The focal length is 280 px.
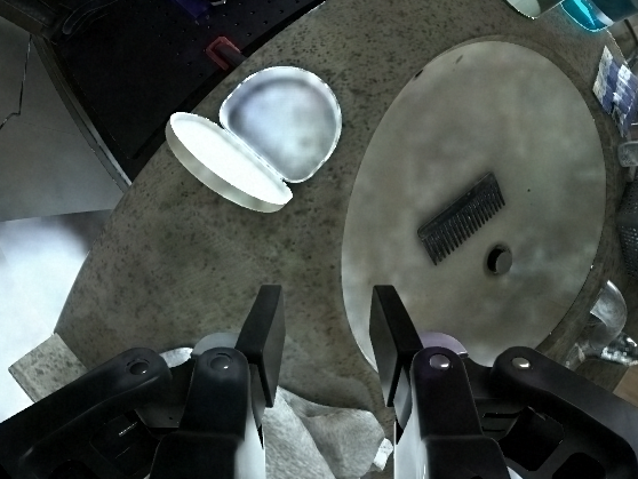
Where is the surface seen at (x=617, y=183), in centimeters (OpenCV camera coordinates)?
(41.1, -7.1, 21.3)

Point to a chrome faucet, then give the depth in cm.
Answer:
(608, 357), 18.4 cm

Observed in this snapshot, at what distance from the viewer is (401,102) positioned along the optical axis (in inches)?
9.83

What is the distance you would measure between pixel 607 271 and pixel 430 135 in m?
0.32

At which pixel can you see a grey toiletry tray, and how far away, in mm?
(629,222), 188 mm

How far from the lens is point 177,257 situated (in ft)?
0.63

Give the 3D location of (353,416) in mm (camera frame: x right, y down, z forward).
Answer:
(28, 147, 196)

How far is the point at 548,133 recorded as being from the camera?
286mm

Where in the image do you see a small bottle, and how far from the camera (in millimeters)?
(630, 158), 184 millimeters

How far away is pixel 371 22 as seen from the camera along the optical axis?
173 millimetres

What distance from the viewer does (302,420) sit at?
177mm

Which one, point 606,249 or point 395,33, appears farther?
point 606,249

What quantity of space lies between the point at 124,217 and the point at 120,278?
52 mm

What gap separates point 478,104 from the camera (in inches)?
11.37

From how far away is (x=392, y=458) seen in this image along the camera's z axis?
0.792 ft

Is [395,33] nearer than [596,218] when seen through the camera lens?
Yes

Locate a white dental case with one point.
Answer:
[273, 117]

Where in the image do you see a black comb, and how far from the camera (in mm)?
(469, 204), 336 mm

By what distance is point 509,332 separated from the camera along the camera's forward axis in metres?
0.31

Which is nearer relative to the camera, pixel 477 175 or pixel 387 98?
pixel 387 98

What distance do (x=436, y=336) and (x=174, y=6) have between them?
0.44 metres

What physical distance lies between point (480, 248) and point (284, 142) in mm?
336
